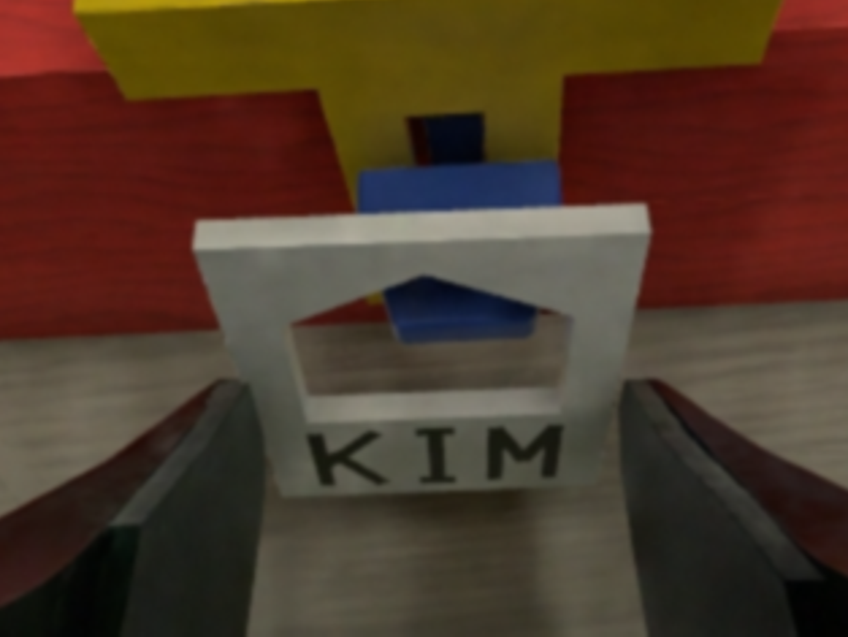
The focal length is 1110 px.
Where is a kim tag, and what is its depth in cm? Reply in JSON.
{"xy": [424, 443], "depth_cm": 15.4}
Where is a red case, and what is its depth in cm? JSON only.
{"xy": [616, 9], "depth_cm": 11.3}
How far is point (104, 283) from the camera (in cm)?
18.8
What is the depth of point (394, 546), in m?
0.19
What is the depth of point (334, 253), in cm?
11.6
